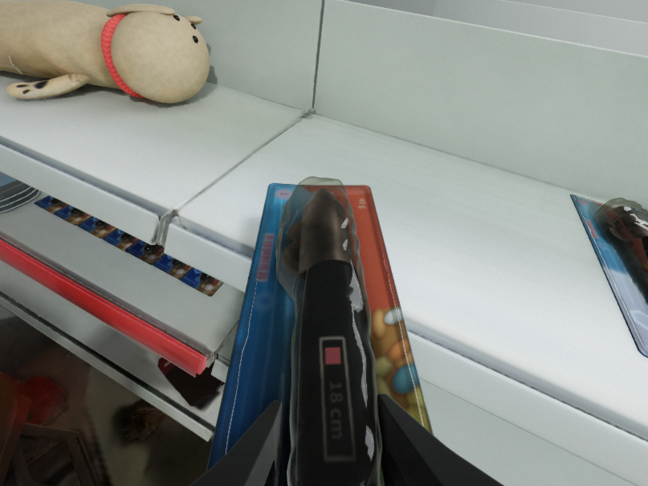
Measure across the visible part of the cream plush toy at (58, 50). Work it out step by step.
Real size ~ 13.0 cm
Edges: (57, 95), (61, 0)
Size in pixels = sqrt((61 - 57)**2 + (95 - 0)**2) = 95 px
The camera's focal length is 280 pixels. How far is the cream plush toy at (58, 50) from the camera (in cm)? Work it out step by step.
Distance = focal length * real size / size in pixels = 280 * 13.0 / 95 = 38.3 cm
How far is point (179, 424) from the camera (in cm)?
119.7
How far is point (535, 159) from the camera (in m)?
0.366
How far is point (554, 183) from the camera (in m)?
0.373
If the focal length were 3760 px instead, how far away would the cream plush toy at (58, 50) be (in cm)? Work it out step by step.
Distance = focal length * real size / size in pixels = 3760 * 13.0 / 95 = 514.5 cm
